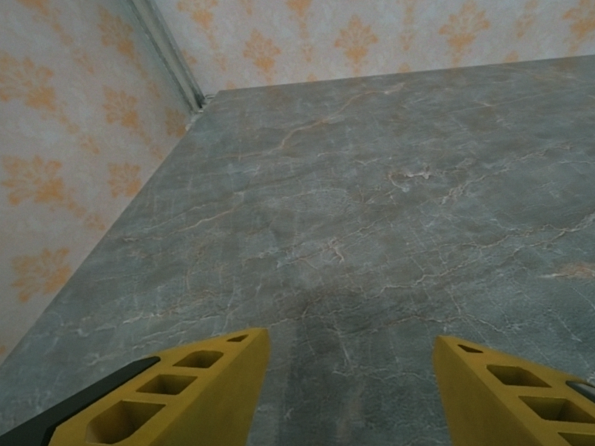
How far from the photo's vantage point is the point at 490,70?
294 mm

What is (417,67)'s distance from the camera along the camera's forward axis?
352 millimetres

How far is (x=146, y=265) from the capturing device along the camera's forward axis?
22.1 centimetres

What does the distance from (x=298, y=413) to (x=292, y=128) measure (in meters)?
0.284

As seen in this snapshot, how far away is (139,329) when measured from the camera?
0.184 meters

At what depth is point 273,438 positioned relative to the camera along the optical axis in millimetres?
121

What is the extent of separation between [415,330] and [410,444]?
0.177 ft

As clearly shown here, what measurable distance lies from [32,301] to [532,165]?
490 mm

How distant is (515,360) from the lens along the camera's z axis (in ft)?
0.190

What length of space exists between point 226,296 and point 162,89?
396 millimetres

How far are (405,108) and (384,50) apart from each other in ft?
0.428

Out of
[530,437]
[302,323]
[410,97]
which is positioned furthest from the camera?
[410,97]

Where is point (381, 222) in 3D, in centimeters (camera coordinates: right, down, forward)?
(7.0, 0.0, 18.8)

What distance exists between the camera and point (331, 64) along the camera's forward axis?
1.255 feet

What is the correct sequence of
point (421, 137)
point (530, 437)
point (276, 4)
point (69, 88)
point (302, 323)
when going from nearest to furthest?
point (530, 437) → point (302, 323) → point (421, 137) → point (69, 88) → point (276, 4)

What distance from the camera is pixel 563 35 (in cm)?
28.1

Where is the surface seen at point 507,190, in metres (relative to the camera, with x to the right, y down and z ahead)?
(0.171, -0.026, 0.176)

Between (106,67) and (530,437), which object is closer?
(530,437)

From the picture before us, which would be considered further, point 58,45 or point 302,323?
point 58,45

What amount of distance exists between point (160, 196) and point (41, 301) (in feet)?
0.534

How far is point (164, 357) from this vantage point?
0.072m

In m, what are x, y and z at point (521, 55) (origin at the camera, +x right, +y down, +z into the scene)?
(0.310, -0.229, 0.307)

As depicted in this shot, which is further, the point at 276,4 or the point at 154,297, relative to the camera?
the point at 276,4
